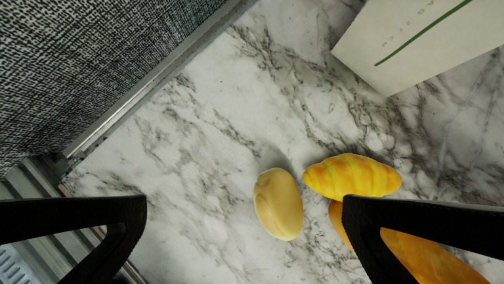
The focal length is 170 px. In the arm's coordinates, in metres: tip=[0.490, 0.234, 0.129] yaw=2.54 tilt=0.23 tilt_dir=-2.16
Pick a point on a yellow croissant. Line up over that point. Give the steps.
Yellow croissant: at (336, 169)
Going straight down, the gripper lands at: (250, 175)
Error right in the picture ≈ 0.107 m
Error up in the picture ≈ 0.010 m
Picture right, in the arm's axes = (cos(yaw), sin(yaw)) = (cos(2.54), sin(2.54)) = (-0.824, 0.566)
Picture up, in the arm's axes = (-sin(yaw), cos(yaw)) = (-0.566, -0.824)
Move = error right × picture right + error up × picture up = 0.107 × (-0.824, 0.566) + 0.010 × (-0.566, -0.824) = (-0.094, 0.052) m
New position = tip + move = (0.490, 0.234) + (-0.094, 0.052) = (0.396, 0.286) m
Length of the move = √((-0.094)² + 0.052²) = 0.107 m
Lined up before the move (within 0.02 m)? 0.107 ≥ 0.02, so no
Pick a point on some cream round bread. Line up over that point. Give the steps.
Cream round bread: at (282, 197)
Going straight down, the gripper lands at: (250, 175)
Error right in the picture ≈ 0.037 m
Error up in the picture ≈ -0.020 m
Picture right, in the arm's axes = (cos(yaw), sin(yaw)) = (cos(2.54), sin(2.54)) = (-0.824, 0.566)
Picture up, in the arm's axes = (-sin(yaw), cos(yaw)) = (-0.566, -0.824)
Move = error right × picture right + error up × picture up = 0.037 × (-0.824, 0.566) + (-0.020) × (-0.566, -0.824) = (-0.019, 0.037) m
New position = tip + move = (0.490, 0.234) + (-0.019, 0.037) = (0.471, 0.271) m
Length of the move = √((-0.019)² + 0.037²) = 0.042 m
Lined up before the move (within 0.02 m)? 0.042 ≥ 0.02, so no
